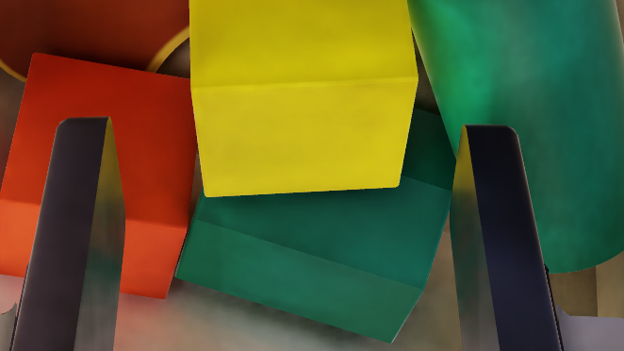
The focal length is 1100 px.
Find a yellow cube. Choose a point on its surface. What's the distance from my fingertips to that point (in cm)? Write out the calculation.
Where the fingertips would meet: at (290, 167), depth ≈ 14.2 cm
Yellow cube: at (312, 102), depth ≈ 14.2 cm
Ahead = object depth - fingertip depth = 14.2 - 14.2 = 0.0 cm
Right of the fingertips ≈ 0.3 cm
Down from the fingertips ≈ -0.8 cm
Straight-line distance = sqrt(ahead^2 + right^2 + down^2) = sqrt(0.0^2 + 0.3^2 + (-0.8)^2) = 0.9 cm
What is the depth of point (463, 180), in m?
0.133
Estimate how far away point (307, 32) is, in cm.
14.3
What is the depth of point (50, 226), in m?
0.119
